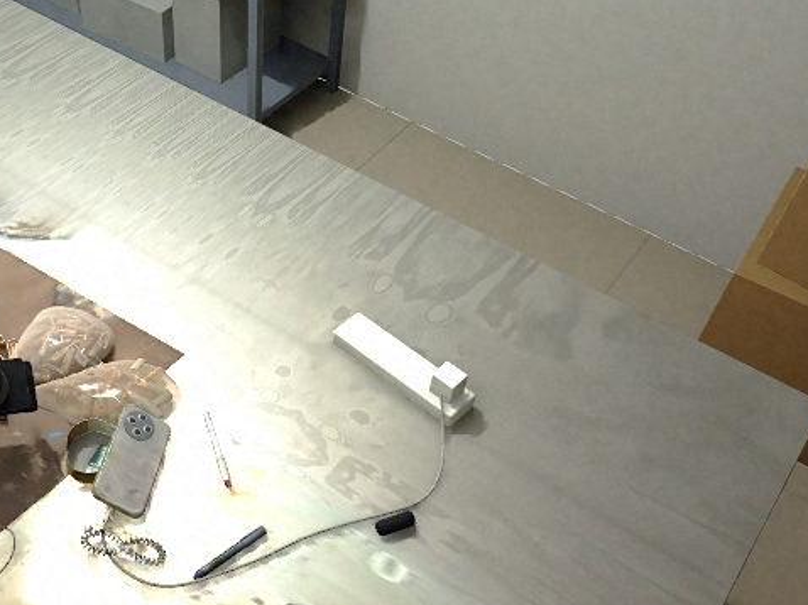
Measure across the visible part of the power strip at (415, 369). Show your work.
Actual size ~ 23.0 cm
Edge pixels: (348, 321), (468, 408)
Size in pixels = sqrt((468 - 348)**2 + (408 - 321)**2) = 148 px
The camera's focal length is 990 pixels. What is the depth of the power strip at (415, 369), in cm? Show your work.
Depth = focal length * actual size / size in pixels = 990 * 23.0 / 148 = 153.9 cm
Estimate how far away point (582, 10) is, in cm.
250.2
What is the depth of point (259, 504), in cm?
132.6
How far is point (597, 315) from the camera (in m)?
1.582
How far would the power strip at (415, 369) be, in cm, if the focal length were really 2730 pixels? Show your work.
Depth = focal length * actual size / size in pixels = 2730 * 23.0 / 148 = 424.3 cm
